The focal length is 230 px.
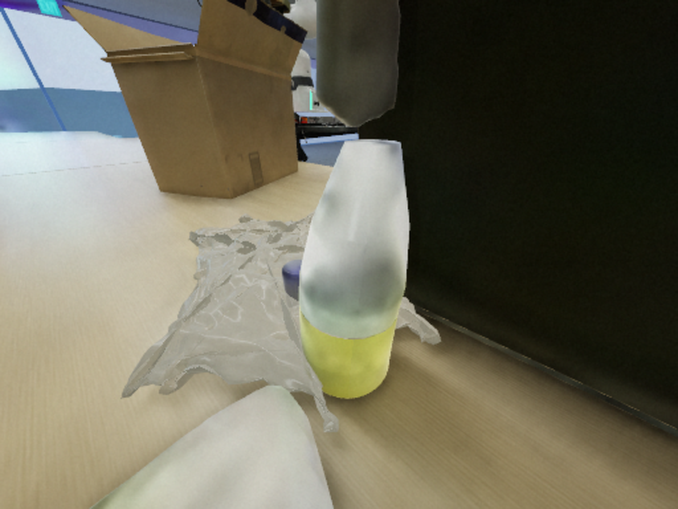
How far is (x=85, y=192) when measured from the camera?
0.57 m

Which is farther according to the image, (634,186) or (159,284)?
(159,284)

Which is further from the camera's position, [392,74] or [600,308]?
[600,308]

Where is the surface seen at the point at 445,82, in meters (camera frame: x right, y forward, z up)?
(0.050, 0.110, 0.081)

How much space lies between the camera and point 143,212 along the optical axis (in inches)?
17.80

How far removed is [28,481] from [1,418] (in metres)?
0.06

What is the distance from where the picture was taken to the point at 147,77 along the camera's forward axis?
0.44 metres

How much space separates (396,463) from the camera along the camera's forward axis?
0.411ft

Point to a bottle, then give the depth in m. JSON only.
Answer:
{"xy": [351, 244], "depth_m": 0.103}

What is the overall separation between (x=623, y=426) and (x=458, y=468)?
10.9cm

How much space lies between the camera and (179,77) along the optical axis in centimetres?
42.1

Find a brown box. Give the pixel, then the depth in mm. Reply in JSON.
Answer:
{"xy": [195, 119], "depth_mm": 453}

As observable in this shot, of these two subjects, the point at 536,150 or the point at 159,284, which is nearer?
the point at 536,150

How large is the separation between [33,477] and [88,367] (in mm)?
67

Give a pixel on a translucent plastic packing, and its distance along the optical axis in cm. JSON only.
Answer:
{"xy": [261, 329], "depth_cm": 17.7}

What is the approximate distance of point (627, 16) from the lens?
7.2 cm

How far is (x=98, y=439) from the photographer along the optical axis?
5.29 inches

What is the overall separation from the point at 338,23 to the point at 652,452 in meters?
0.26

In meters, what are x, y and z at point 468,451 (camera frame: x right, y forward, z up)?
(0.072, 0.130, -0.109)

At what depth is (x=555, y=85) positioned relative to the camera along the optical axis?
0.291 ft
